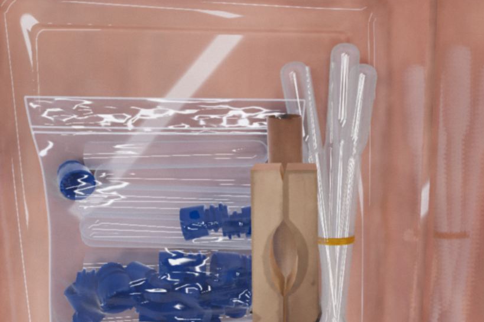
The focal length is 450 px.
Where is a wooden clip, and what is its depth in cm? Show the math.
Position in the image: (279, 198)
Opposite edges: (250, 309), (321, 309)
Apparent size = 321 - 250 = 71 px
True size ≈ 1.8 cm
Distance from the camera = focal length × true size / apparent size = 450 × 1.8 / 71 = 11.4 cm
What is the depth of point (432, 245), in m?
0.165
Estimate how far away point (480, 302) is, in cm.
13.4
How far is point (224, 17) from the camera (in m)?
0.190
